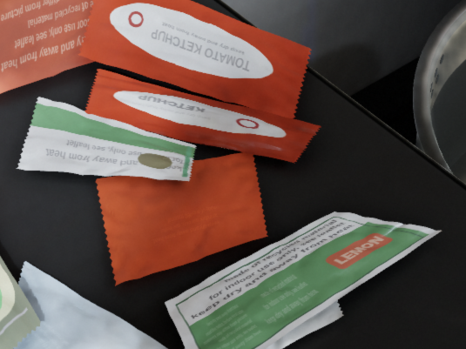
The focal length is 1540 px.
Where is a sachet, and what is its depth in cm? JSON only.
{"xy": [63, 146], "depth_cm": 47.2}
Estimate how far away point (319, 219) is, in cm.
44.6
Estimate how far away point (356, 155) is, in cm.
47.9
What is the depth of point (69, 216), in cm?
45.8
